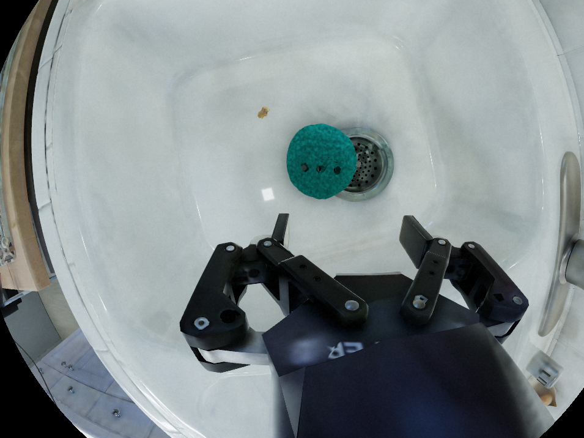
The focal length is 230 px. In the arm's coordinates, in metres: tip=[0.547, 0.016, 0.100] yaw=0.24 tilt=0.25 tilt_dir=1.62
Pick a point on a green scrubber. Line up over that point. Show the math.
Green scrubber: pixel (329, 149)
Going straight down, the gripper lands at: (321, 196)
Gap right in the picture ~ 0.004 m
Gap up in the picture ~ 0.064 m
Picture right, in the arm's axes = (cos(yaw), sin(yaw)) = (cos(0.24), sin(0.24)) = (0.971, 0.238)
Picture up, in the arm's axes = (-sin(yaw), cos(yaw)) = (-0.238, 0.971)
Move = gap right * picture right + gap up * picture up = 0.004 * (0.971, 0.238) + 0.064 * (-0.238, 0.971) = (-0.011, 0.063) m
Goal = tip + move = (0.547, 0.016) + (-0.011, 0.063) = (0.536, 0.079) m
Length of the move = sqrt((-0.011)**2 + 0.063**2) = 0.064 m
Already lined up (within 0.02 m)? 0.064 >= 0.02, so no
